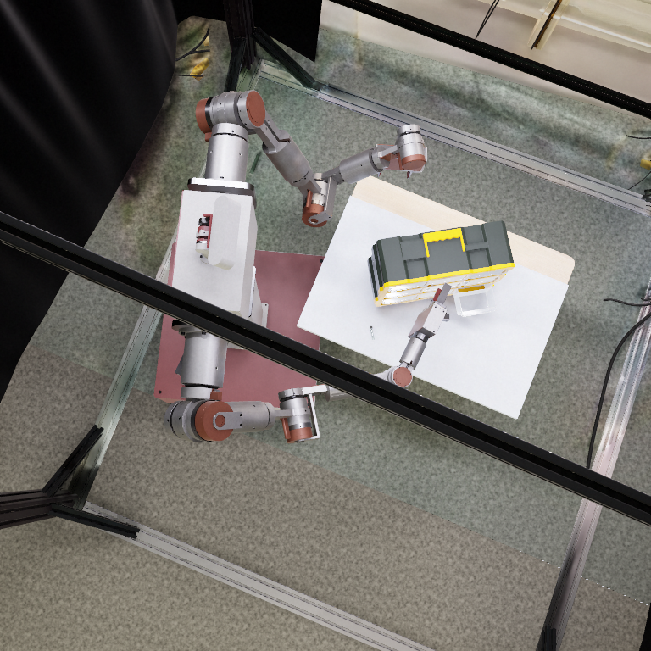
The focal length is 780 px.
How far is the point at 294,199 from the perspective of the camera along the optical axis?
3.26m

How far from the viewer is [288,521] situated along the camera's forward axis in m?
3.03

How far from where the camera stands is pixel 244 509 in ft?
9.94

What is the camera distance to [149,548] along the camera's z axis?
2.98 metres

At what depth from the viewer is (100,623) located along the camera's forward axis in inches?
115.68

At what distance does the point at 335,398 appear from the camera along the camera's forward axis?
7.245ft

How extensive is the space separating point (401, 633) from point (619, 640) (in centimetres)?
84.4

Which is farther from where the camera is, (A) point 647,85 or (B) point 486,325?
(A) point 647,85

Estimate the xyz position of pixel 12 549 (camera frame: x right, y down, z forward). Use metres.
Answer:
(-1.201, 0.859, 2.974)

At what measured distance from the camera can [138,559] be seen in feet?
9.79

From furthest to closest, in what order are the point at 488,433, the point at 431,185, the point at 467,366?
1. the point at 431,185
2. the point at 467,366
3. the point at 488,433

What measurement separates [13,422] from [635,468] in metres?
2.48

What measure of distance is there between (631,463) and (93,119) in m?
2.45

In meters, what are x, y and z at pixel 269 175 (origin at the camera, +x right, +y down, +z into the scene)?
(-0.234, -0.635, 3.274)

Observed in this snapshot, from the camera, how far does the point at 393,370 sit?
2.24m

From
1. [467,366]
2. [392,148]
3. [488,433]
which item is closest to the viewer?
[488,433]

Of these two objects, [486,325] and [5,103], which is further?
[486,325]

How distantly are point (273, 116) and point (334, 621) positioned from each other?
6.796ft

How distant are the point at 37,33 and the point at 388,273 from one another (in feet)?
3.96

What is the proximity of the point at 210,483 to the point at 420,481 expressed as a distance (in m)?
0.83

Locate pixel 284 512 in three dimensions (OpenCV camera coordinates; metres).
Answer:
(-0.161, 0.731, 3.033)

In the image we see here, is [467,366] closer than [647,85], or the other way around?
[467,366]

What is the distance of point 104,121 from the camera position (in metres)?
2.84
